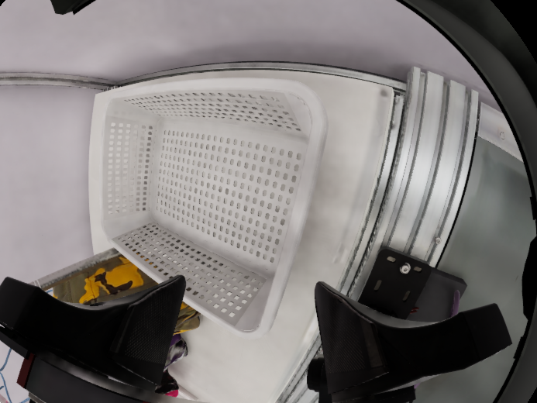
Taken left-right from the claw, the white plastic basket at (297, 94) is located 30 mm right.
The left/right gap between the gripper fingers and the spot at (228, 241) measures 39 mm left.
To be in line with the spot at (323, 178), the fingertips should slide 80 mm right.
Straight-line range from the fingertips to the spot at (139, 8): 308 mm.
The axial distance from the jaws to the white plastic basket at (297, 94) is 96 mm.
The range from the camera to the spot at (228, 241) is 346 mm.
